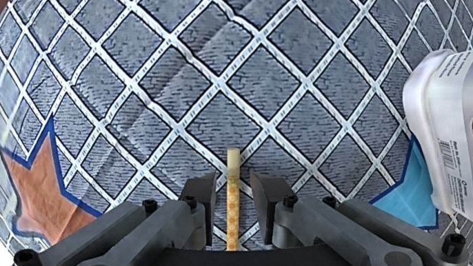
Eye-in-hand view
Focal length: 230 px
Query: Figure out the distance from the fingertips to the point at (429, 54). Use cm. Reply in plain English.
Result: Estimated at 20.2 cm.
Query: Check whether the point at (407, 89) lies right of the TCP.
Result: yes
Query: What's the camera's distance to the point at (407, 89)? Use cm. Reply in plain English.
Result: The depth is 14.2 cm.
Query: What horizontal-and-vertical displacement aligns the gripper with the point at (405, 102)? Use cm. Reply in plain English.
Result: 14.1 cm to the right and 4.7 cm up.
